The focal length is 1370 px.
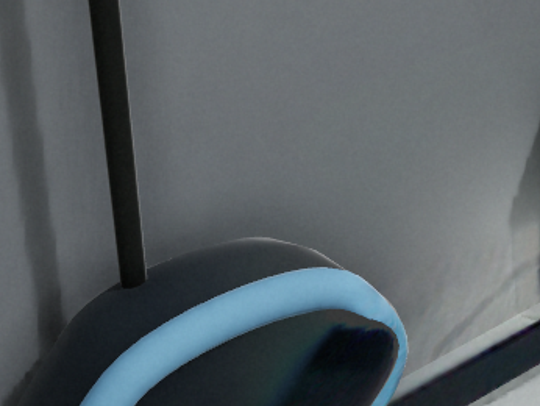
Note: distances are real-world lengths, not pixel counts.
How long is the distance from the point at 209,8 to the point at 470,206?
8.7 centimetres

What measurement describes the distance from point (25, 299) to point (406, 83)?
0.248ft

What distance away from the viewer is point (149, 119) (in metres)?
0.208

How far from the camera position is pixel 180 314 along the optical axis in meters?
0.191

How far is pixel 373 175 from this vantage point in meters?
0.246

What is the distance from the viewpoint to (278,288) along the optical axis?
0.196 metres

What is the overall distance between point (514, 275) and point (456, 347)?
2.0cm

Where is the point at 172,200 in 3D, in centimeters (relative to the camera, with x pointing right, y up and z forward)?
(-1.6, 0.0, 22.0)

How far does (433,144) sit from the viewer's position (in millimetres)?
252

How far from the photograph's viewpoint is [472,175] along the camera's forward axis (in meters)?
0.264

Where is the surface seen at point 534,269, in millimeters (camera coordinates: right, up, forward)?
(57, -14, 295)

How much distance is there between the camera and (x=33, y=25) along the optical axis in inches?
7.36

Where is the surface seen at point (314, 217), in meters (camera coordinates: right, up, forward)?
(0.008, -0.003, 0.242)

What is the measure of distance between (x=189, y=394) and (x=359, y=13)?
0.069 m

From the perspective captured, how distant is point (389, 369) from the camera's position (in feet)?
0.733

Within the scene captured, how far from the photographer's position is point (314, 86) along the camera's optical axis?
22.5 centimetres
